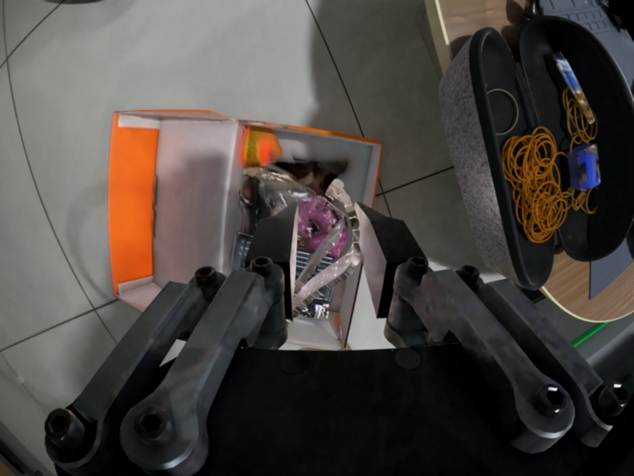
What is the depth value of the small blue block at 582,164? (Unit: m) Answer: 0.139 m
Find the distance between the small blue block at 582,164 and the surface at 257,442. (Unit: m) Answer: 0.224 m
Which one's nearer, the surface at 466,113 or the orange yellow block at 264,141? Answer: the surface at 466,113
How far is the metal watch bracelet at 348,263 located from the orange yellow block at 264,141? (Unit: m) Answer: 0.286 m
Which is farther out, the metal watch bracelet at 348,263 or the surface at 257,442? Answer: the metal watch bracelet at 348,263
